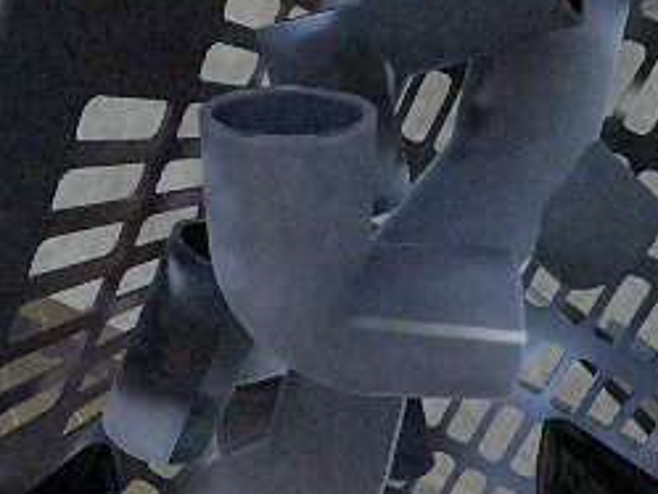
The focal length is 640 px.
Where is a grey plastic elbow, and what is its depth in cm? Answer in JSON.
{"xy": [276, 236], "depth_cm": 16.1}
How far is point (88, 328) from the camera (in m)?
0.200
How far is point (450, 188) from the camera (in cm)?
21.3
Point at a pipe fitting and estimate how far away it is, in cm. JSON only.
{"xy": [194, 379], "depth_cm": 21.5}
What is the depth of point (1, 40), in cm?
12.0
